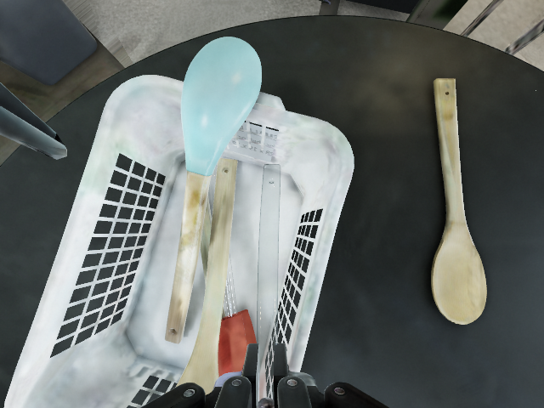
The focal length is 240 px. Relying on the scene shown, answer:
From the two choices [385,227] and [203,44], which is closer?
[385,227]

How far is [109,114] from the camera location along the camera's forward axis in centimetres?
18.2

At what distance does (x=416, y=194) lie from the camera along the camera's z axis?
298 mm

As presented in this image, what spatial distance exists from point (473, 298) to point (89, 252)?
0.40 meters

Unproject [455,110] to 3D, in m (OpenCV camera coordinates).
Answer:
(0.229, -0.117, 0.299)

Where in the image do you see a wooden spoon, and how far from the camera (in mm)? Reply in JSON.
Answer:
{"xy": [459, 287], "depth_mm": 281}

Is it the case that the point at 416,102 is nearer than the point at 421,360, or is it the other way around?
the point at 421,360

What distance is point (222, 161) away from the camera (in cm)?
28.5

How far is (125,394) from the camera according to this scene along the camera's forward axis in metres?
0.22

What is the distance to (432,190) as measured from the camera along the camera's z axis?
29.9 centimetres

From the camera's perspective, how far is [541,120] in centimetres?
31.0

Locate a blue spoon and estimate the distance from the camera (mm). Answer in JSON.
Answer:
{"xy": [223, 99], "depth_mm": 166}

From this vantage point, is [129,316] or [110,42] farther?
[110,42]

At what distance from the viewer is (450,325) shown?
283 mm

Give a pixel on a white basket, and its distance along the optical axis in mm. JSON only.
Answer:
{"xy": [106, 367], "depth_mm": 237}

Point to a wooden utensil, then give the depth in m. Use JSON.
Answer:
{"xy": [223, 194], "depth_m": 0.264}

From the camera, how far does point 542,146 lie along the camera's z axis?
1.004 ft

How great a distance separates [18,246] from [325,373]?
1.293 feet

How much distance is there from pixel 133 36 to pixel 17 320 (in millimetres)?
1304

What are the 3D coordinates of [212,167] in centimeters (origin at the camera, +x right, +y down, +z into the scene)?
(-4.6, -2.8, 18.5)

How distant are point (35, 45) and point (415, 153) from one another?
1391 mm
